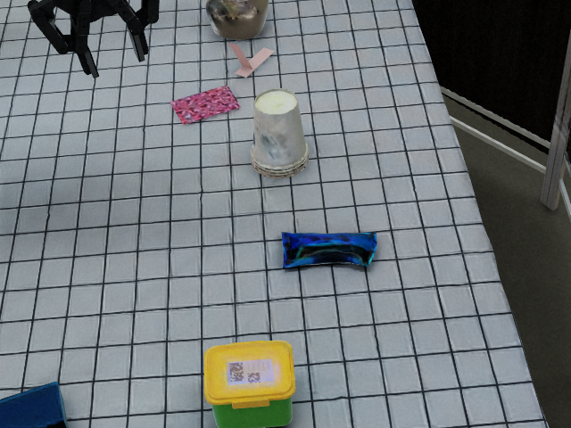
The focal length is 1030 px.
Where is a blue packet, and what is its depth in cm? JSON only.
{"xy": [363, 242], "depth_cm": 119.3}
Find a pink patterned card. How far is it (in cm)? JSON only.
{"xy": [207, 99], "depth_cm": 142.7}
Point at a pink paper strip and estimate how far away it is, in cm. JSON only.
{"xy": [253, 63], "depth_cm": 148.1}
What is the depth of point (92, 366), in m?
1.105
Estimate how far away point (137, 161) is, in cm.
134.2
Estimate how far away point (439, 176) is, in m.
1.291
